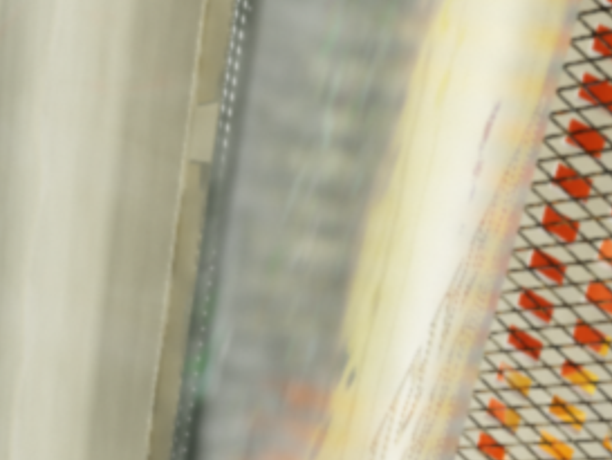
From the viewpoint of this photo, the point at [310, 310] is 8.5 centimeters away.
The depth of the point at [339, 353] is 9.9 centimeters.
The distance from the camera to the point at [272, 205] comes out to 6.8 centimeters.
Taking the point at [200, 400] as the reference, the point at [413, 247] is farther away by 5.1 centimeters.
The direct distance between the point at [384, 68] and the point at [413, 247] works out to 3.5 centimeters.
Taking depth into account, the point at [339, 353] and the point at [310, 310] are 1.5 centimeters apart.
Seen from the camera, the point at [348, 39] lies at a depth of 7.3 centimeters.
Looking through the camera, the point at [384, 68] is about 8.4 centimeters away.
